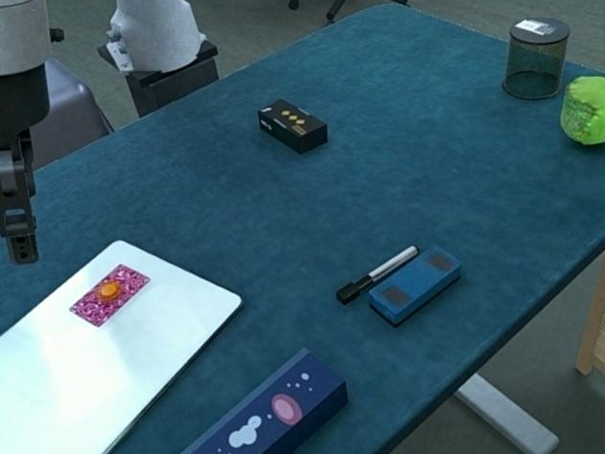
Any idea how far the black box located at (306, 136) is from the blue whiteboard eraser located at (429, 277)?
=> about 322mm
Any idea how far the surface at (65, 72) is from the surface at (431, 244)?
=> about 804mm
Any idea how far the surface at (413, 147) is from the pink card located at (91, 314)?
=> about 499mm
Any idea how far the surface at (394, 170) is from the surface at (466, 267)?
=> about 205mm
Any idea how far the surface at (45, 254) is from the surface at (350, 93)?
=> about 545mm
the depth at the black box located at (306, 136)?
=> about 898mm
Distance from camera: which is greater, the blue whiteboard eraser located at (429, 277) or the surface at (45, 254)?
=> the surface at (45, 254)
distance camera the pink card located at (91, 314)
=> about 711mm
